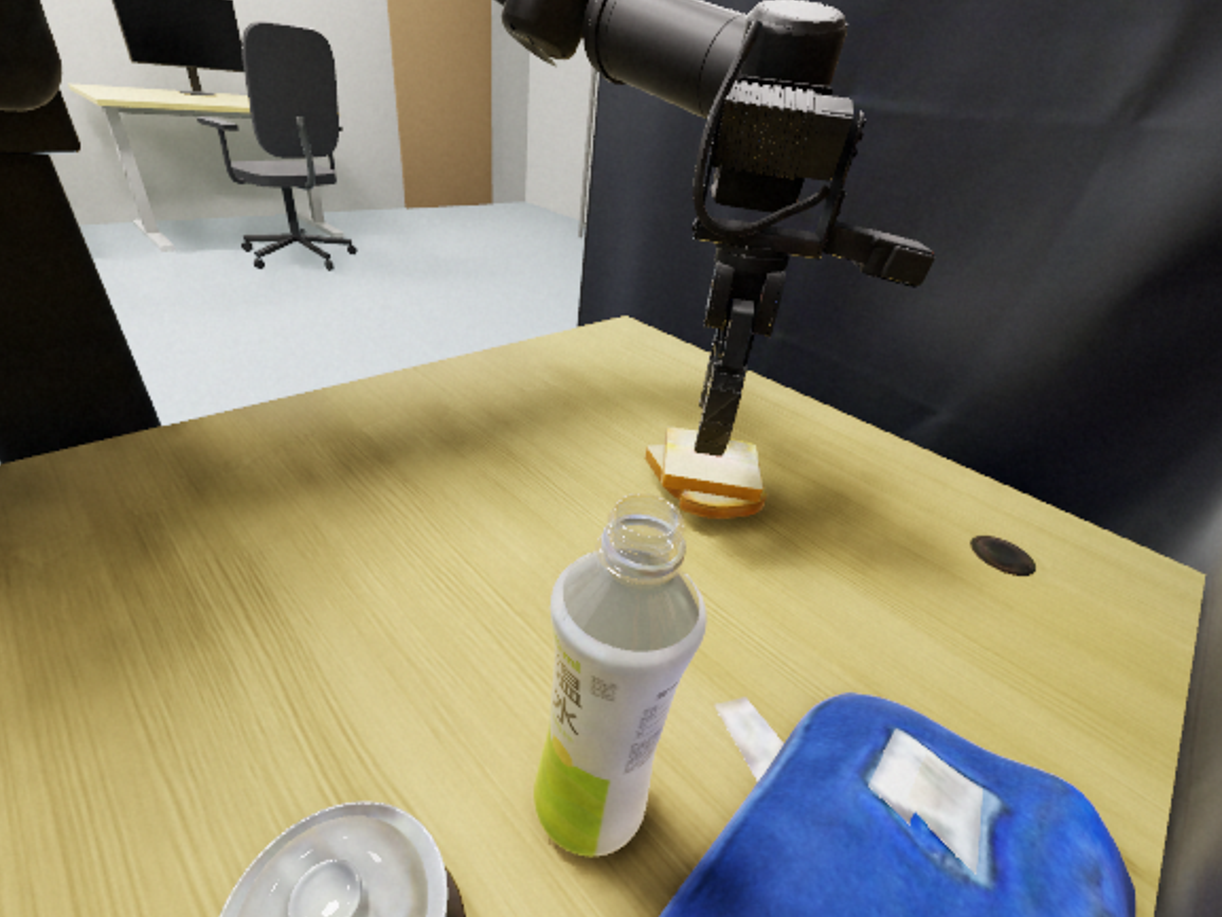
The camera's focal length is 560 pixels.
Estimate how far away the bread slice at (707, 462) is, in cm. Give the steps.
Physical size ≈ 9.6 cm
Endpoints: (663, 456), (760, 471)
Apparent size = √((760 − 663)² + (471 − 456)²) = 98 px
Depth = focal length × physical size ÷ apparent size = 560 × 9.6 ÷ 98 = 54.9 cm
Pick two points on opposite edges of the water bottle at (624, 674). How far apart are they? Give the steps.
Physical size ≈ 5.3 cm
Endpoints: (553, 668), (679, 680)
Apparent size = √((679 − 553)² + (680 − 668)²) = 127 px
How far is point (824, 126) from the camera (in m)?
0.369
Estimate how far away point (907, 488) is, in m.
0.638
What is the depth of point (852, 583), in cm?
50.1
